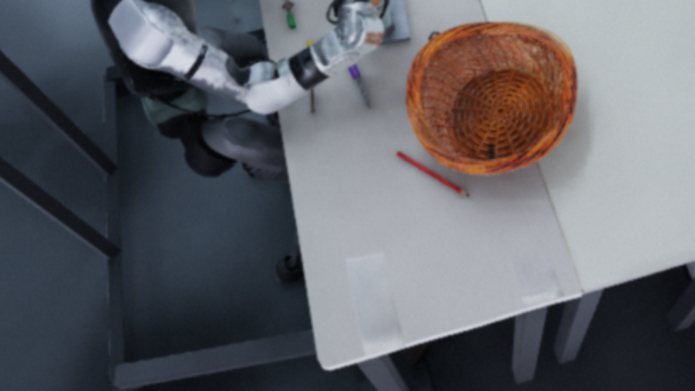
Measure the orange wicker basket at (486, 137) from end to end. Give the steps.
Real size ≈ 26.8 cm
Endpoints: (406, 98), (576, 98)
Size in the image = 576 − 406 = 170 px
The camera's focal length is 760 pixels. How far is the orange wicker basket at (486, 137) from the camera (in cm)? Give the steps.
Distance = focal length × real size / size in the image = 760 × 26.8 / 170 = 119.8 cm
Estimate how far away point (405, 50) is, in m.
1.34
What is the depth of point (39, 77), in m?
2.30
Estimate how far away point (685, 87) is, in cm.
126.9
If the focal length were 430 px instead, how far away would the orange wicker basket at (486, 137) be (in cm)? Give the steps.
Distance = focal length × real size / size in the image = 430 × 26.8 / 170 = 67.8 cm
